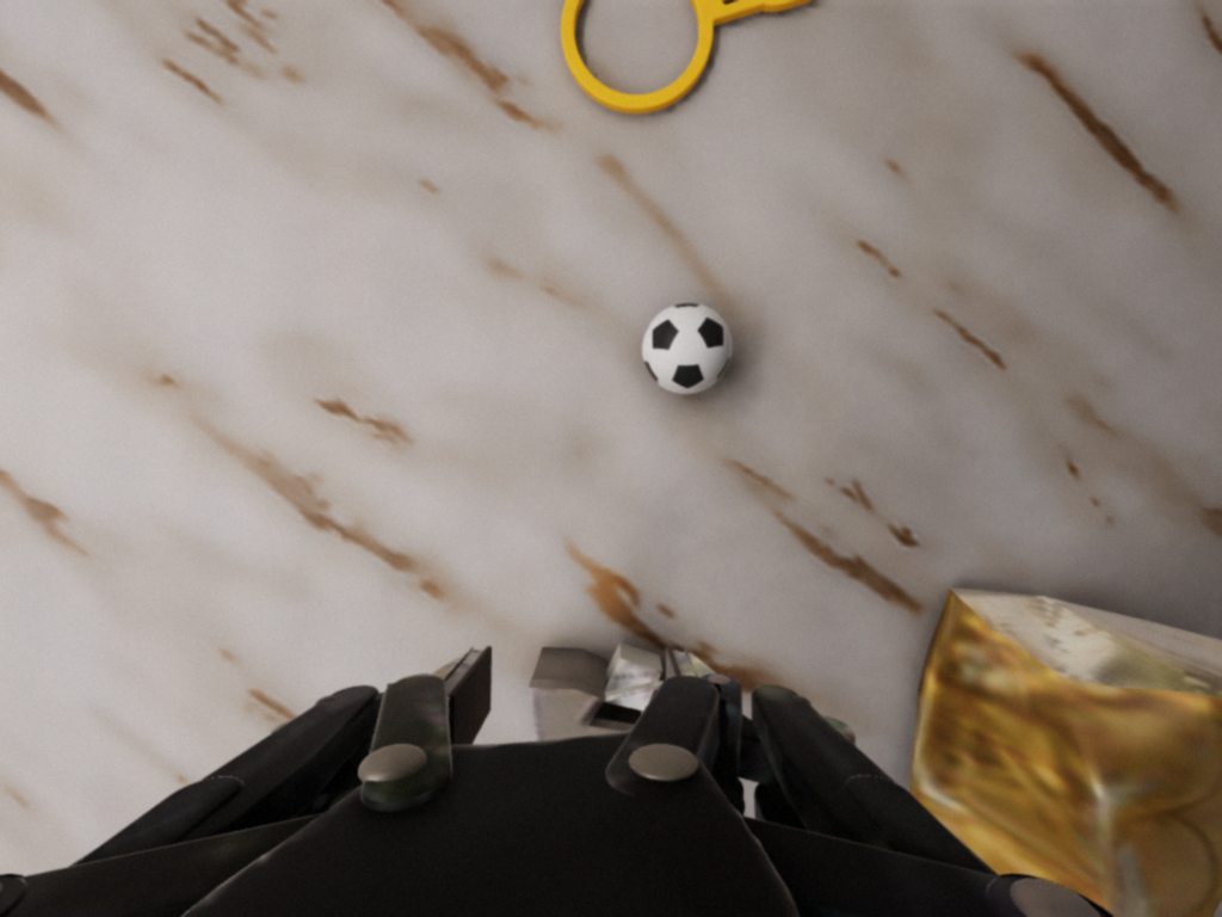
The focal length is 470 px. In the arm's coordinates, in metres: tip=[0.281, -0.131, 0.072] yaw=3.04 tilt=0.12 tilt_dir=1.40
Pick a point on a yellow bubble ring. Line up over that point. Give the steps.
Yellow bubble ring: at (720, 14)
Spot straight below the gripper: (588, 608)
Gap right in the image ≈ 0.055 m
Gap up in the image ≈ 0.244 m
Image right, in the arm's axes = (cos(yaw), sin(yaw)) = (cos(3.04), sin(3.04)) = (-0.995, 0.101)
Image up, in the arm's axes = (-sin(yaw), cos(yaw)) = (-0.101, -0.995)
Move = gap right * image right + gap up * image up = 0.055 * (-0.995, 0.101) + 0.244 * (-0.101, -0.995) = (-0.079, -0.237) m
Target = tip + move = (0.281, -0.131) + (-0.079, -0.237) = (0.202, -0.368) m
Length of the move = sqrt((-0.079)^2 + (-0.237)^2) = 0.250 m
Lined up to begin with (within 0.02 m)? 0.250 >= 0.02, so no
